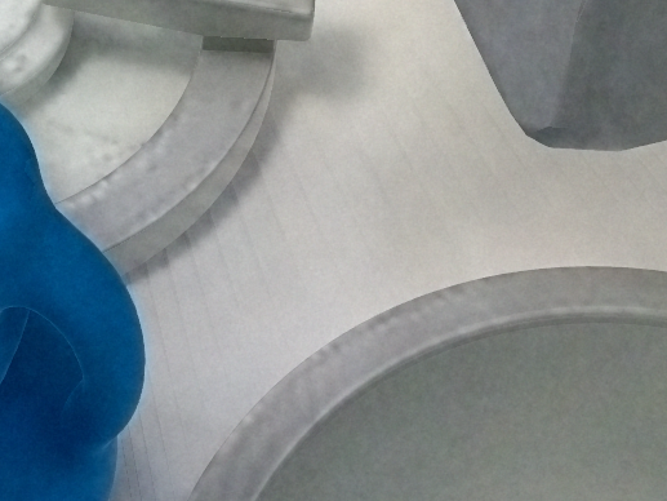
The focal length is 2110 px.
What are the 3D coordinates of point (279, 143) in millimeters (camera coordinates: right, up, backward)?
(-10, 19, -382)

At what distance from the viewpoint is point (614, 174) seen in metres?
0.385

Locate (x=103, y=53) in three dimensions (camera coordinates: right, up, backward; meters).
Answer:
(-0.042, 0.036, -0.386)

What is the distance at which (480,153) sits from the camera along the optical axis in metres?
0.385

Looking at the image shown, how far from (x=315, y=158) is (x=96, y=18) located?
0.049 metres

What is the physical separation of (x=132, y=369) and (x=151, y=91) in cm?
11.3

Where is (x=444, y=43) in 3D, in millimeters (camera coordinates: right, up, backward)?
(21, 39, -398)

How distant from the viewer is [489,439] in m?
0.382

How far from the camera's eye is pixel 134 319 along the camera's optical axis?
10.96 inches

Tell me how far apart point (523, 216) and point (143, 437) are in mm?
81

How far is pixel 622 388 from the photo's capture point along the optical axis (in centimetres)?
38.0

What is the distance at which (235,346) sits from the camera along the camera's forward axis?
358mm

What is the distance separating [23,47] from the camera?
1.226ft

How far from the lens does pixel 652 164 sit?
1.271 ft

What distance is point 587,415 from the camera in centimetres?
38.3

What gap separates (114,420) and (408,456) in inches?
3.89
